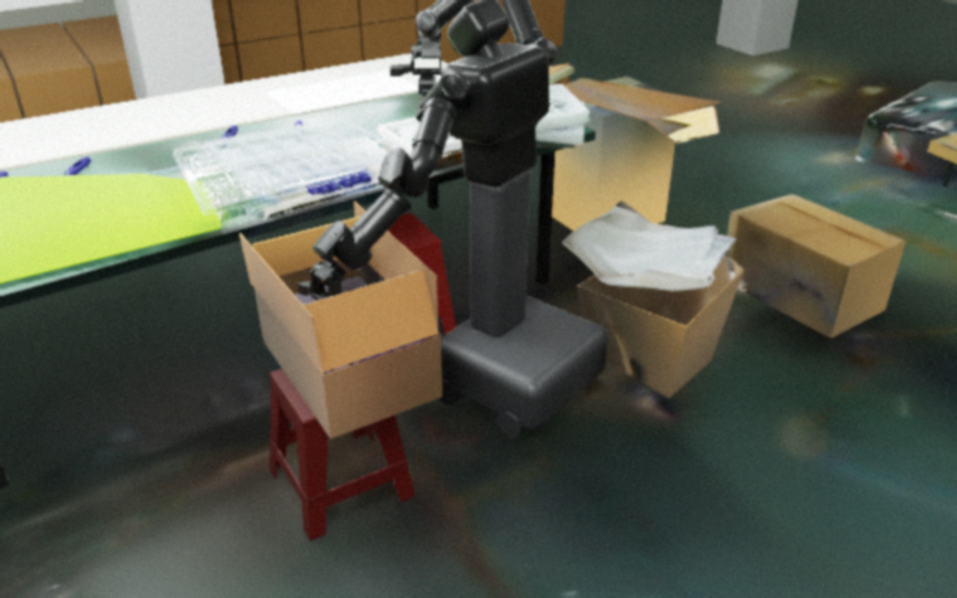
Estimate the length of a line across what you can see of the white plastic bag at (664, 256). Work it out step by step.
True size ≈ 54.9 cm
Endpoints: (574, 231), (714, 270)
Size in the image = √((714 − 574)² + (270 − 231)²) = 145 px
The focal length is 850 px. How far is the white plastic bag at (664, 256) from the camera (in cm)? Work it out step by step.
Depth = focal length × true size / size in the image = 850 × 54.9 / 145 = 321.8 cm
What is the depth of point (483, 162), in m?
2.598
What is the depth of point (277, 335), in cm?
246.6
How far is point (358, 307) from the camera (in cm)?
218.7
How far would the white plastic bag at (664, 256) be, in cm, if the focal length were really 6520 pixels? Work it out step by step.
Depth = focal length × true size / size in the image = 6520 × 54.9 / 145 = 2468.6 cm
